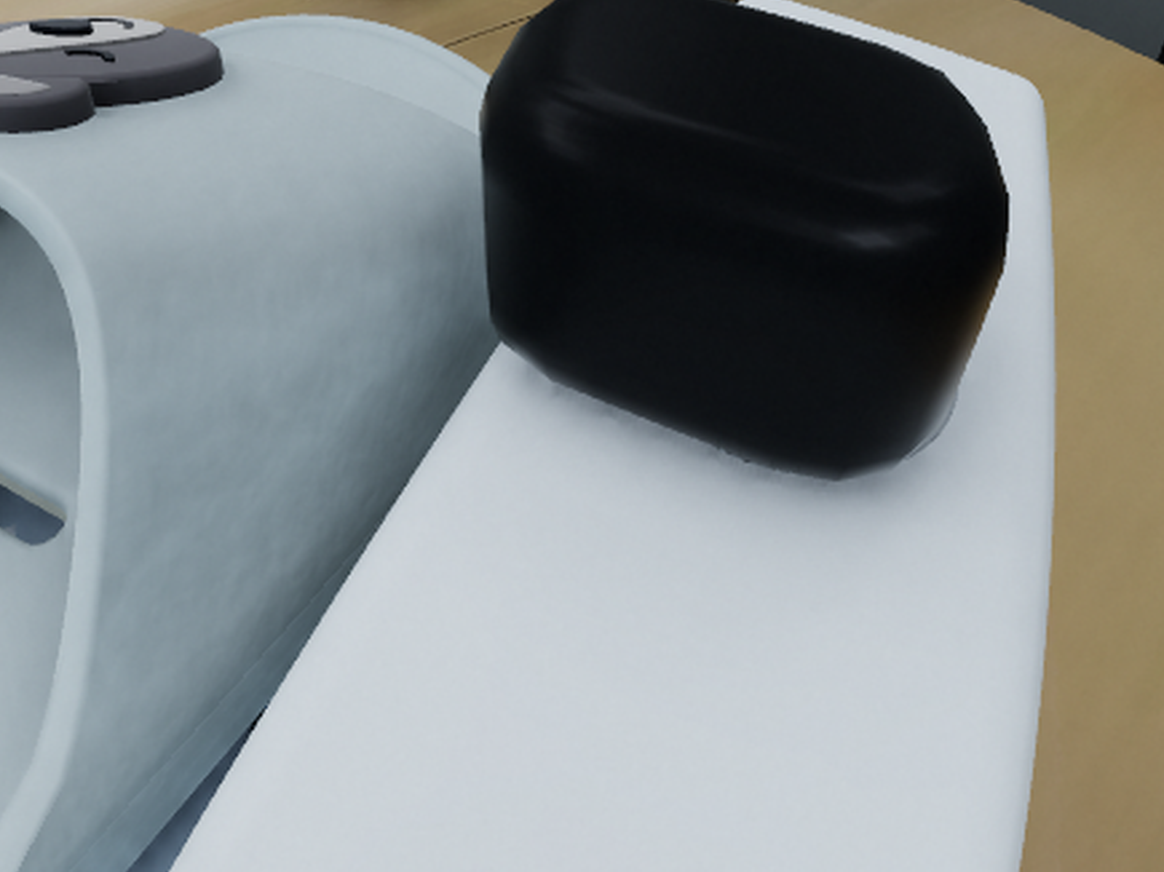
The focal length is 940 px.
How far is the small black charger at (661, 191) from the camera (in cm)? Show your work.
True span ≈ 3.7 cm
Opposite edges: (479, 120), (984, 318)
Span in the image = √((984 − 479)² + (318 − 120)²) = 542 px
Distance from the camera = focal length × true span / span in the image = 940 × 3.7 / 542 = 6.4 cm
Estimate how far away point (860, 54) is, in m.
0.072
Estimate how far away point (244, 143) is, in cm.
8.0
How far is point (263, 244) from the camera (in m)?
0.072
